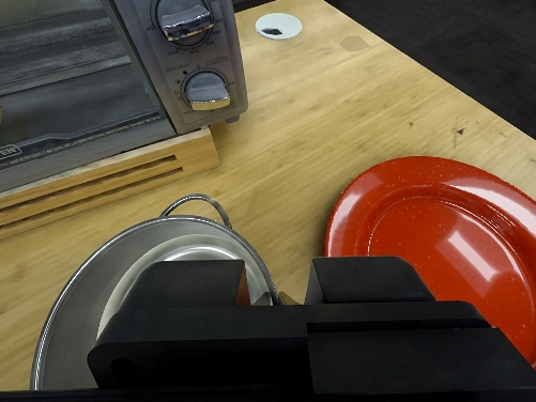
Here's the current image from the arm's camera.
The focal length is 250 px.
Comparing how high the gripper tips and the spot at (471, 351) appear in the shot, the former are higher.
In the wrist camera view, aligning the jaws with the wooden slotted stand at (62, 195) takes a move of 20.9 cm to the left and 0.5 cm up.
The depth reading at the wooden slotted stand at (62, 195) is 25.3 cm.
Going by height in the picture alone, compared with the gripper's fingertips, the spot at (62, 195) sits higher.
